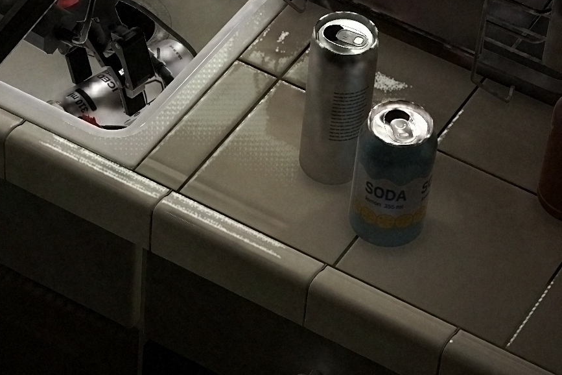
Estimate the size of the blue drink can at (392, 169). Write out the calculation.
Actual span ≈ 12.8 cm
Opposite edges: (380, 247), (404, 100)
Apparent span = √((404 - 380)² + (247 - 100)²) = 149 px
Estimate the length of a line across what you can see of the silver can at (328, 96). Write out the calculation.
Actual span ≈ 5.7 cm
Opposite edges: (305, 94), (372, 102)
Apparent span = √((372 - 305)² + (102 - 94)²) = 67 px
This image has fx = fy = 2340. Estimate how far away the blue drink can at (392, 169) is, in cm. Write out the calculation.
Depth = focal length × actual span / apparent span = 2340 × 12.8 / 149 = 201.0 cm
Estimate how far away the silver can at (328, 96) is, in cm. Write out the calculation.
Depth = focal length × actual span / apparent span = 2340 × 5.7 / 67 = 199.1 cm
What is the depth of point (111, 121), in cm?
231.5
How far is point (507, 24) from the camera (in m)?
2.119
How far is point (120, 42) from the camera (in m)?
2.226
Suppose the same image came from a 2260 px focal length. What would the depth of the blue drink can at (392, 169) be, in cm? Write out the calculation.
Depth = focal length × actual span / apparent span = 2260 × 12.8 / 149 = 194.1 cm
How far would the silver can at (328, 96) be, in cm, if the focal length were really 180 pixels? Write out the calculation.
Depth = focal length × actual span / apparent span = 180 × 5.7 / 67 = 15.3 cm
